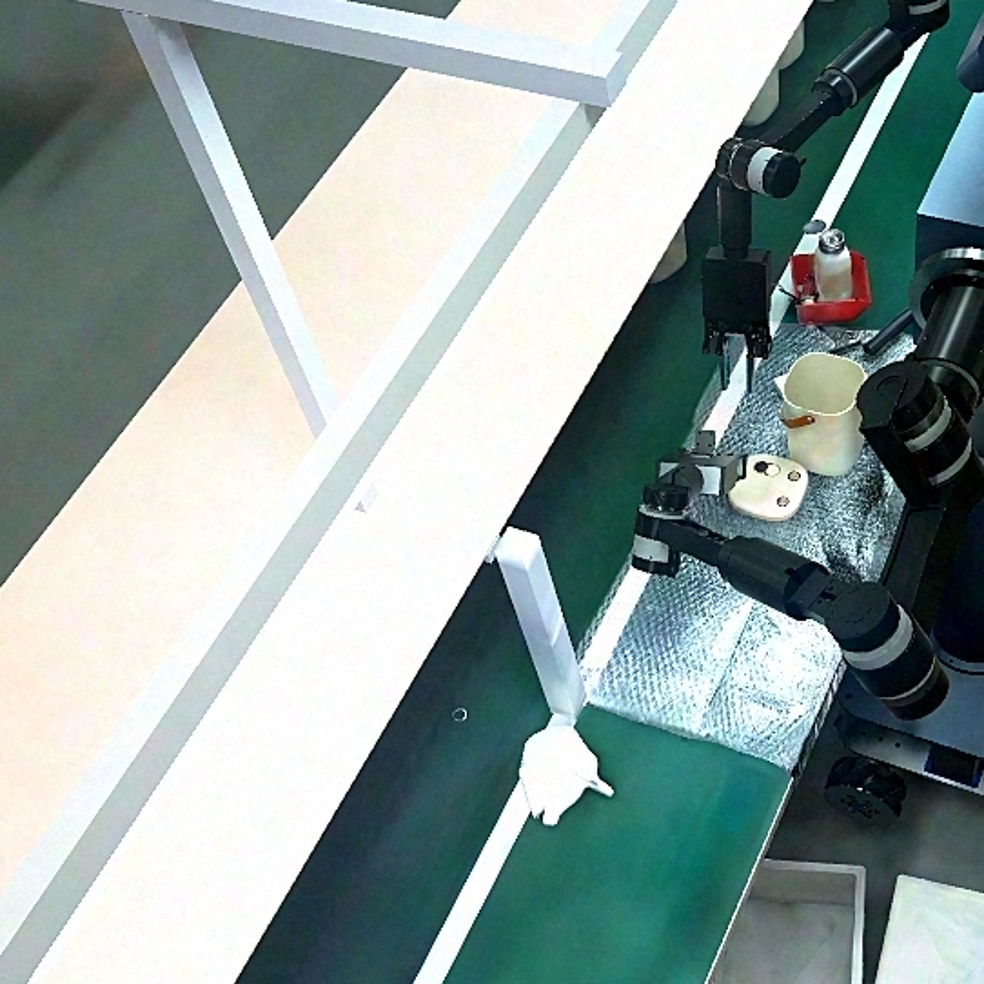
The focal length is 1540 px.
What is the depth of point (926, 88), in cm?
285.7
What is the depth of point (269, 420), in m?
2.01
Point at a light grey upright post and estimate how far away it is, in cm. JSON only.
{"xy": [545, 612], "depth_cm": 193.4}
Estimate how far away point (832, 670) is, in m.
2.13
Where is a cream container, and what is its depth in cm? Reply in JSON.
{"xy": [825, 385], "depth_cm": 233.8}
